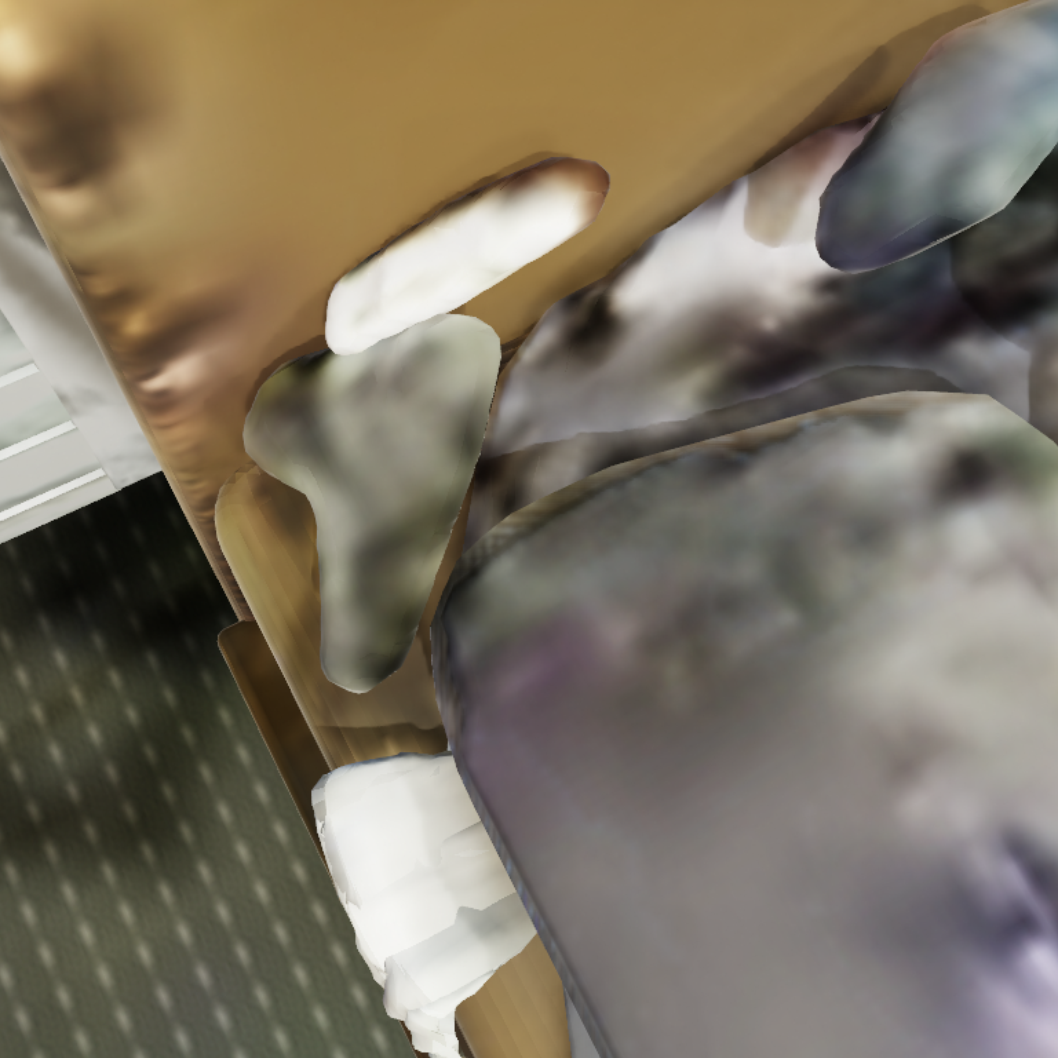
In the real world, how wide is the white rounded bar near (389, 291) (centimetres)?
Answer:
2.3 centimeters
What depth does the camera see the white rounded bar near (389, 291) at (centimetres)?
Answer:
33.2 centimeters from the camera.
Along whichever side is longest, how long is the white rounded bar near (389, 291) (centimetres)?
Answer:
8.2 centimeters or so.
